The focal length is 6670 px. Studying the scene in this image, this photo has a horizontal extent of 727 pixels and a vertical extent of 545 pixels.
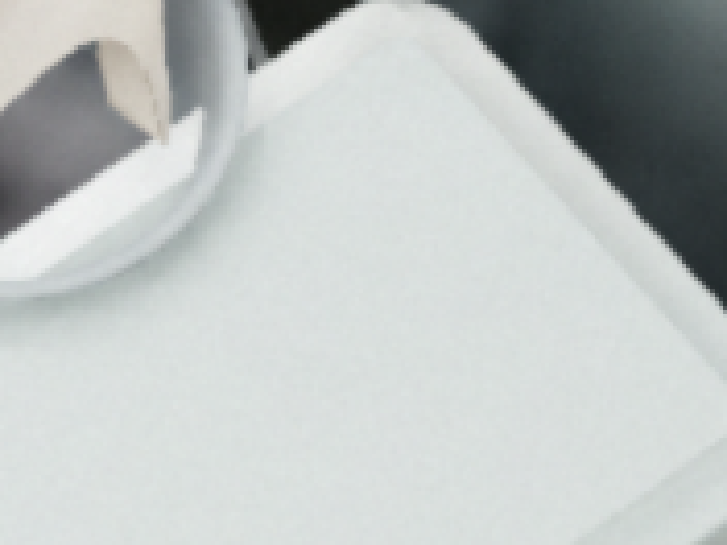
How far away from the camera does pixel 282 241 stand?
3245mm

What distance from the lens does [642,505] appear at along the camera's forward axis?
3.20 m

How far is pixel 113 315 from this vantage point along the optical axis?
322.0 centimetres

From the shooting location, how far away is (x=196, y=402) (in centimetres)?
320.2

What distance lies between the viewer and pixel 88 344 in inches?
126.46

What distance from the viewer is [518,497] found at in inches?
125.64

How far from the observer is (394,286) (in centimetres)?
323.8

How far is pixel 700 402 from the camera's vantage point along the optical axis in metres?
3.22
